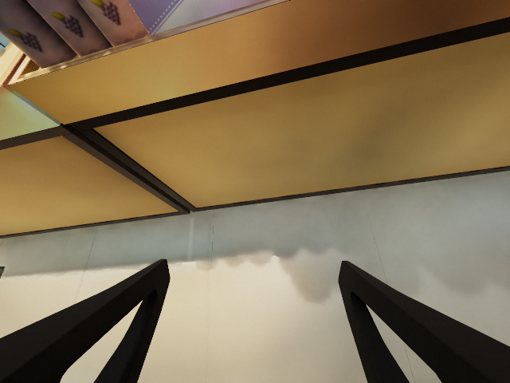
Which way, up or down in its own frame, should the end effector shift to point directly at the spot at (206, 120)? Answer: up
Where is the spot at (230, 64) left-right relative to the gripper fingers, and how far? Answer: left by 44 millimetres
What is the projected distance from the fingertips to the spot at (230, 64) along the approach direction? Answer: about 329 millimetres
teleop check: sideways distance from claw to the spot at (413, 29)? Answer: right by 234 millimetres
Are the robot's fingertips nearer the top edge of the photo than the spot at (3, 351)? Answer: yes
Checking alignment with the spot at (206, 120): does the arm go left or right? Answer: left
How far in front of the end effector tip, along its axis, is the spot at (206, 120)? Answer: about 424 millimetres
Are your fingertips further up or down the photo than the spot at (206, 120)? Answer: down
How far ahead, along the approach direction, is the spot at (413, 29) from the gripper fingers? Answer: about 311 millimetres
